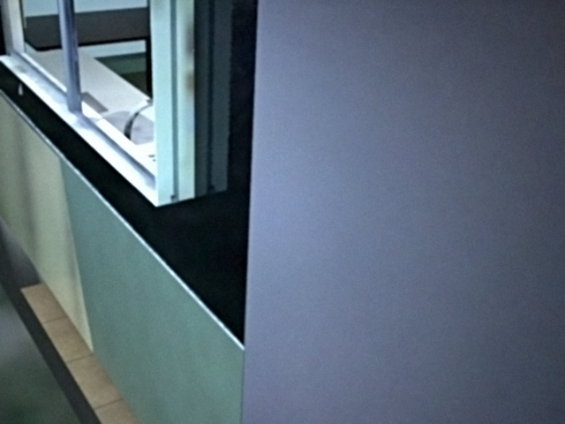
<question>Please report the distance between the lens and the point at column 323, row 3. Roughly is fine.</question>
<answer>4 ft</answer>
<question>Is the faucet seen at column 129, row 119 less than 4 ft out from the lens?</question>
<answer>No</answer>
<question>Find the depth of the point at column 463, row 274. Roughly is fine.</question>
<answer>4 ft</answer>
